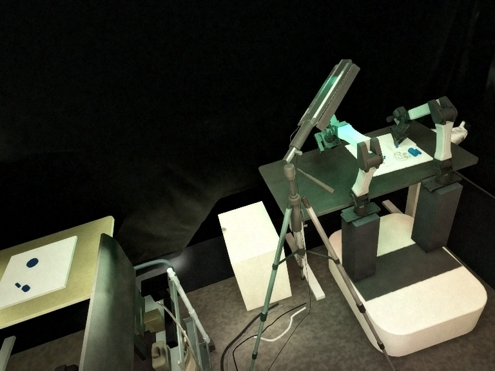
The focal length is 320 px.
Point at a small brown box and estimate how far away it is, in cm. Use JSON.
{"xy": [151, 319], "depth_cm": 134.9}
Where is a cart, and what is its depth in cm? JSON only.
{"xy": [202, 348], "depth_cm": 195.9}
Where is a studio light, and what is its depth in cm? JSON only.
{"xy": [315, 111], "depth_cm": 128.5}
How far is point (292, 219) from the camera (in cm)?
141.8
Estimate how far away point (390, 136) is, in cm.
216.1
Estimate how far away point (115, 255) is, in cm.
127.3
